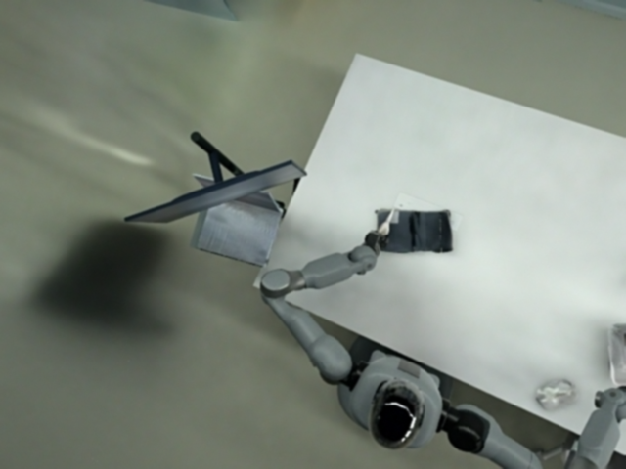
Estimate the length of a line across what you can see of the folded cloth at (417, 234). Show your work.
Physical size ≈ 17.9 cm
Opposite edges: (417, 211), (417, 251)
Size in the image = 251 − 211 = 40 px
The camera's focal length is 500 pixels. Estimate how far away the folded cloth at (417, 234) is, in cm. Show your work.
Depth = focal length × physical size ÷ size in the image = 500 × 17.9 ÷ 40 = 223.8 cm
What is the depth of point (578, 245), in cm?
201.4
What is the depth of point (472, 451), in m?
1.472
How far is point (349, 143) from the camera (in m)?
2.262
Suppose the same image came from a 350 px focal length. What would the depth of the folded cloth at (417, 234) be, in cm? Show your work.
Depth = focal length × physical size ÷ size in the image = 350 × 17.9 ÷ 40 = 156.6 cm
